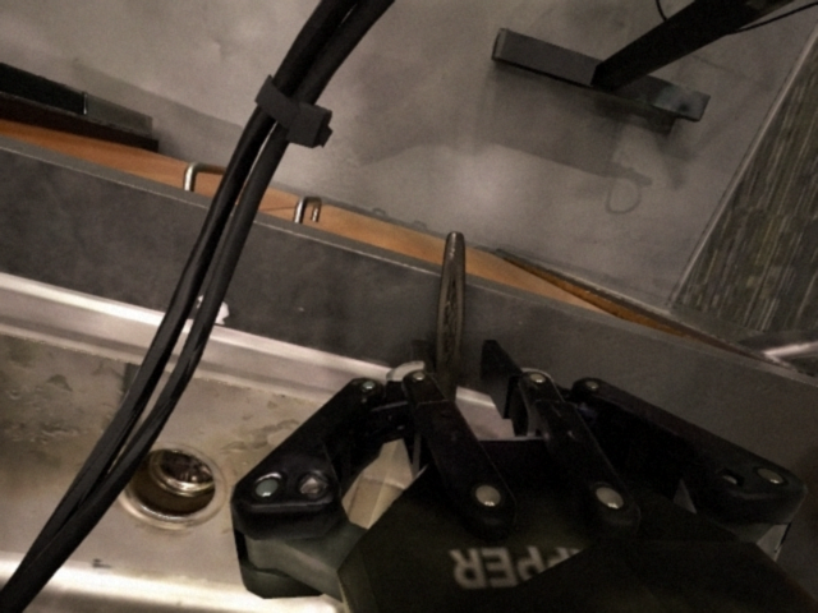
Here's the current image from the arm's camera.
Q: Relative to the hand, does the point at x=160, y=551 fall on the left or right?
A: Left
Q: Estimate how far the point at x=764, y=385 sits to the left or right of the gripper tips.
A: Right: 0.196 m
Q: How far away from the fingertips is the dark fork?
A: 0.014 m
Q: how much further does the gripper need to advance to be level with the point at x=243, y=339
A: 0.012 m
Q: Is the gripper going to be short of the point at x=160, y=551 even after moving 0.3 m in the direction it points? Write 1 for yes and 0 for no.
A: 0
Q: Estimate the vertical offset, in the gripper's frame, from the end-effector axis to the point at x=160, y=551.
A: Down: 0.302 m
Q: Please tell me how far I should go up or down in the end effector's frame to center on the point at x=243, y=339.
A: Up: 0.006 m
